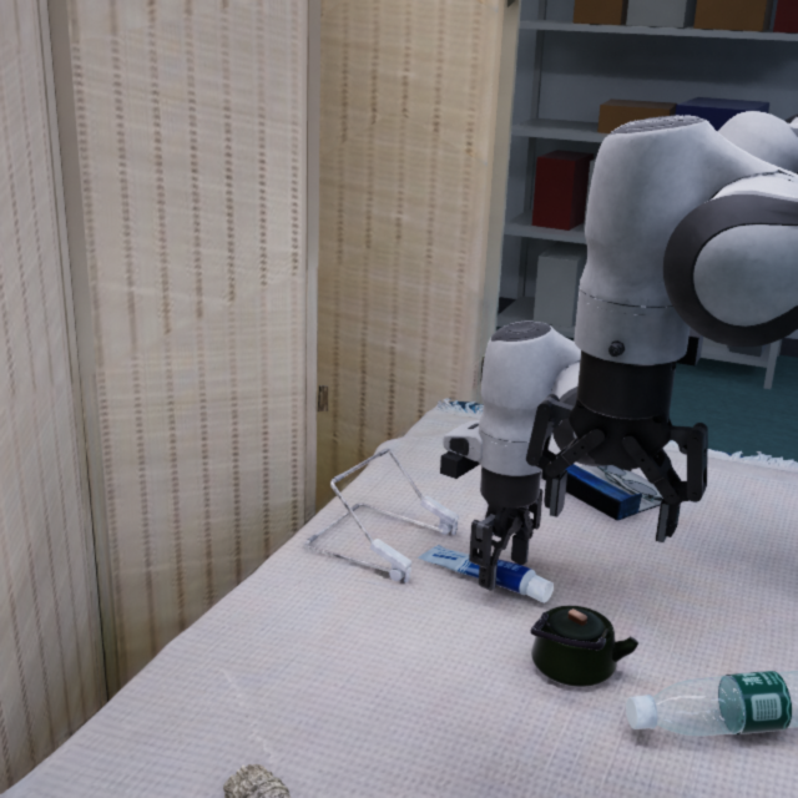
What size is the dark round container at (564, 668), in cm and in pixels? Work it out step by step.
True span ≈ 10.6 cm
Opposite edges: (538, 619), (612, 674)
Span in the image = sqrt((612 - 538)^2 + (674 - 619)^2) = 92 px
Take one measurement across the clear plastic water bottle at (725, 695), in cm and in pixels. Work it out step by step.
True span ≈ 6.0 cm
Opposite edges: (724, 674), (729, 734)
Span in the image = sqrt((729 - 724)^2 + (734 - 674)^2) = 60 px
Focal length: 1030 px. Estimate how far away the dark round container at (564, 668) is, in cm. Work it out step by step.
Depth = focal length * true span / span in the image = 1030 * 10.6 / 92 = 118.7 cm
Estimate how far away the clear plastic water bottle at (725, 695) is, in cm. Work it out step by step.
Depth = focal length * true span / span in the image = 1030 * 6.0 / 60 = 103.0 cm
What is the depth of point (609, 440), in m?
0.84
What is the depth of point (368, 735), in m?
1.08
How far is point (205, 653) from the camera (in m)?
1.20
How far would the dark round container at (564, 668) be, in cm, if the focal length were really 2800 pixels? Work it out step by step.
Depth = focal length * true span / span in the image = 2800 * 10.6 / 92 = 322.6 cm
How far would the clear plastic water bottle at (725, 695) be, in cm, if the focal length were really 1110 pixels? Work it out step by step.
Depth = focal length * true span / span in the image = 1110 * 6.0 / 60 = 111.0 cm
